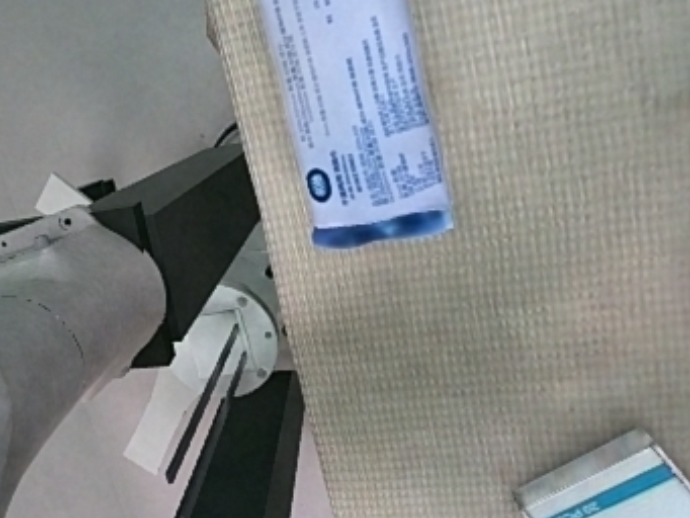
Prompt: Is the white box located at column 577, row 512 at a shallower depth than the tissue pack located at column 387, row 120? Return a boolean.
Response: false

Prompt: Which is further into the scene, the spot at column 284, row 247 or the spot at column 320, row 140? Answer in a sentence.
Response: The spot at column 284, row 247, it's more distant.

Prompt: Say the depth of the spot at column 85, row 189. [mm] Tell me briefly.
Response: Approximately 1068 millimeters.

